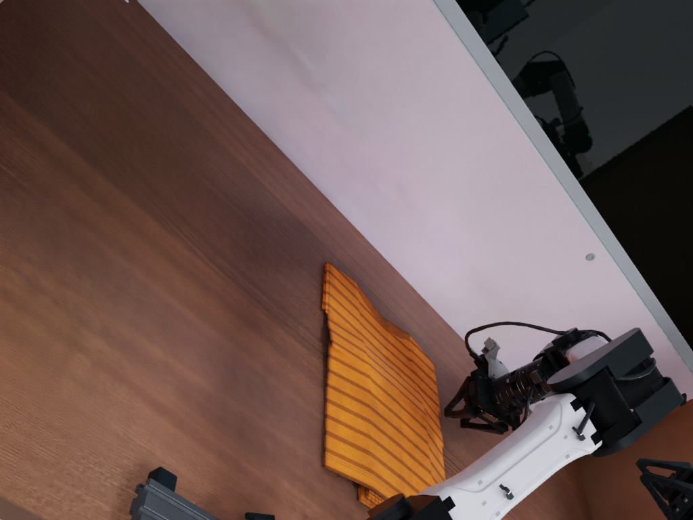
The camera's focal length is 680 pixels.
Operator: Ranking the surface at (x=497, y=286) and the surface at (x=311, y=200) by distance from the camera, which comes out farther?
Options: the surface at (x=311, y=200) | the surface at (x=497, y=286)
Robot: the surface at (x=497, y=286)
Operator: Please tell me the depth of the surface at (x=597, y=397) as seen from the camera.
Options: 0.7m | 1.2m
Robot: 0.7m
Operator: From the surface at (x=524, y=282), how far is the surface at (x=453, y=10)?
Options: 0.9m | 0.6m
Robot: 0.6m
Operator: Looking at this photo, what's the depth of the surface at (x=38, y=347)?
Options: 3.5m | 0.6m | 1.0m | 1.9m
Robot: 0.6m
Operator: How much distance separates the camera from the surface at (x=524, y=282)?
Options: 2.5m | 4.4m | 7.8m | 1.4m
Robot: 1.4m
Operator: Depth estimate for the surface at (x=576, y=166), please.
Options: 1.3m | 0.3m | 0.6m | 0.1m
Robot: 1.3m
